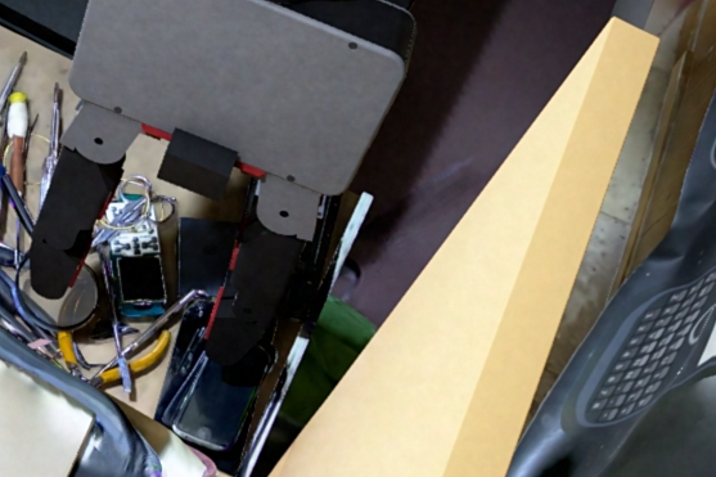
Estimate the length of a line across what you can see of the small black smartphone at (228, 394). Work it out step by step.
True size ≈ 4.5 cm
Opposite edges: (194, 380), (251, 405)
Apparent size = √((251 − 194)² + (405 − 380)²) = 62 px
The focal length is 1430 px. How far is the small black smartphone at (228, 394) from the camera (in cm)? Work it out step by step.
Distance = focal length × true size / apparent size = 1430 × 4.5 / 62 = 103.8 cm
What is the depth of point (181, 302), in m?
1.07
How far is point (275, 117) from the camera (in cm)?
81.5
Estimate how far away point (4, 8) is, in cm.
147.7
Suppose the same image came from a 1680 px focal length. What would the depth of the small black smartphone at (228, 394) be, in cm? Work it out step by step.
Distance = focal length × true size / apparent size = 1680 × 4.5 / 62 = 121.9 cm
